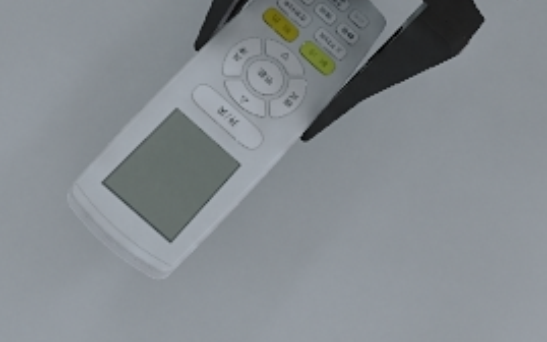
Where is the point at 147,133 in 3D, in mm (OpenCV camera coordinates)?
(-46, -14, 323)

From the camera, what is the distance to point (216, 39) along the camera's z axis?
34.5cm

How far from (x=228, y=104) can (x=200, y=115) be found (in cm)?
1.2

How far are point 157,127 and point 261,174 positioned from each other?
0.138 ft

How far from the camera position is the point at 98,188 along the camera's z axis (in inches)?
12.24

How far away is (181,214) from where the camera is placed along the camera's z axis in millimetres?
317

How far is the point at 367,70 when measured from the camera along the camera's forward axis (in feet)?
1.057

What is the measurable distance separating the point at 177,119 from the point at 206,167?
0.83 inches

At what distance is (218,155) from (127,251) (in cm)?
4.9

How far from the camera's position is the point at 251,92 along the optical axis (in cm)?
34.2

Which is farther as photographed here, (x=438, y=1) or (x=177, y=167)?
(x=177, y=167)

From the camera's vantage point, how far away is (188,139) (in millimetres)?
327

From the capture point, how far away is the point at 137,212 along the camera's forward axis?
0.312 m

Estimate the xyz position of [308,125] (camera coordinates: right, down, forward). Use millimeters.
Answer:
(14, -18, 346)

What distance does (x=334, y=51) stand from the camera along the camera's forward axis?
35.9 cm

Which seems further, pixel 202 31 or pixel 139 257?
pixel 202 31

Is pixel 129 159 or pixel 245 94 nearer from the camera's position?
pixel 129 159
